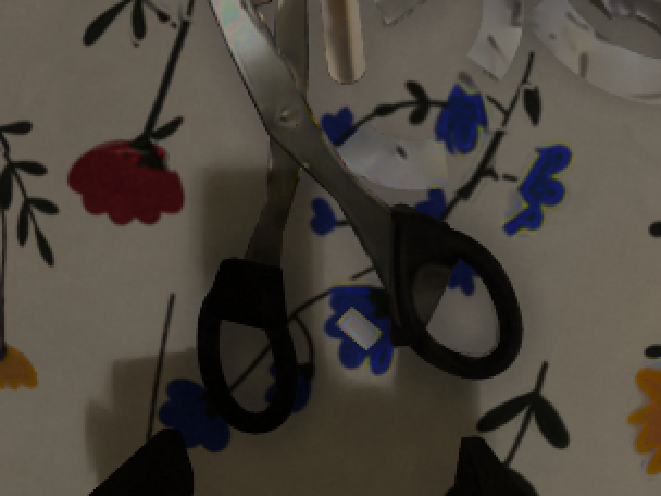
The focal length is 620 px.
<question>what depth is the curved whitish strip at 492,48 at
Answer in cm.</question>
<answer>Approximately 13.9 centimeters</answer>
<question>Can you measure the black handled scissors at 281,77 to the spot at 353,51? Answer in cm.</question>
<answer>Approximately 1.8 centimeters</answer>
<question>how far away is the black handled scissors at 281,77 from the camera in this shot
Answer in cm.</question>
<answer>Approximately 14.3 centimeters</answer>
